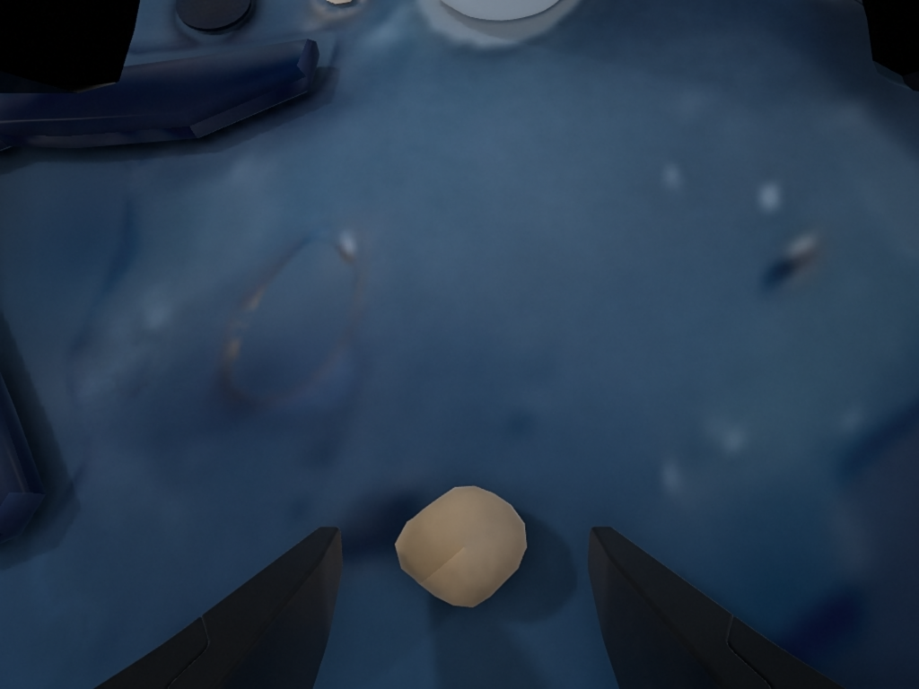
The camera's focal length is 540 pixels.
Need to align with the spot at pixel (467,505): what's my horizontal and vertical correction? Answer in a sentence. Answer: To face the spot at pixel (467,505) head-on, the hand should translate 0.1 centimeters to the right and 0.6 centimeters up.
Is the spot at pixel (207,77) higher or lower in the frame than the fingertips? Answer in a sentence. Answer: In the frame, the spot at pixel (207,77) appears higher than the fingertips.
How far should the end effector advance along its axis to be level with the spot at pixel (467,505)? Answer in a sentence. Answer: Along the gripper's pointing direction, the spot at pixel (467,505) lies ahead of the fingertips by 0.8 centimeters.
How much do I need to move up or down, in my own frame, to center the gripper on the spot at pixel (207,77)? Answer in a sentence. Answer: Relative to where the jaws point in the wrist view, the spot at pixel (207,77) is 11.0 centimeters up.
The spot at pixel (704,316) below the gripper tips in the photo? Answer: No.
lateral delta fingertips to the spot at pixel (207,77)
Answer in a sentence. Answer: Compared with the fingertips, the spot at pixel (207,77) sits off to the side by 8.4 centimeters to the left.
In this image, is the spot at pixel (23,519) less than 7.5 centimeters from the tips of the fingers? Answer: No.
